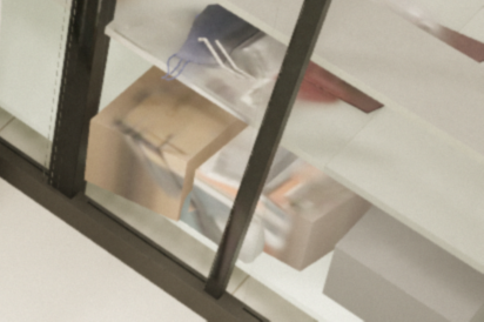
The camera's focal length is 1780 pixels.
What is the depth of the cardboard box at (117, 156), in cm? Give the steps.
Actual size ≈ 14.3 cm
Edges: (88, 143), (157, 175)
Size in the image = √((157 − 88)² + (175 − 143)²) = 76 px
Distance = focal length × actual size / size in the image = 1780 × 14.3 / 76 = 334.9 cm
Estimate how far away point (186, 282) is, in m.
3.348
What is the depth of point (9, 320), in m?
3.336
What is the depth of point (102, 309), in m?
3.369
